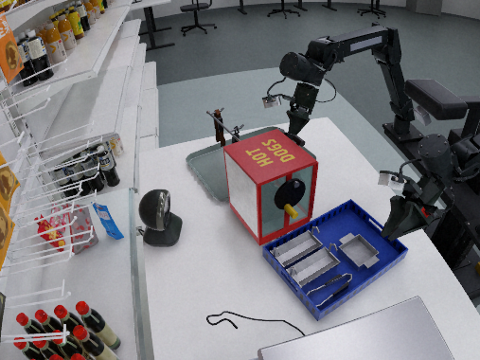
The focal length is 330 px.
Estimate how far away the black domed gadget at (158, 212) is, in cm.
80.5
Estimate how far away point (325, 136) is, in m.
1.078
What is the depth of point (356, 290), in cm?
64.8
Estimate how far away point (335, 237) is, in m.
0.774
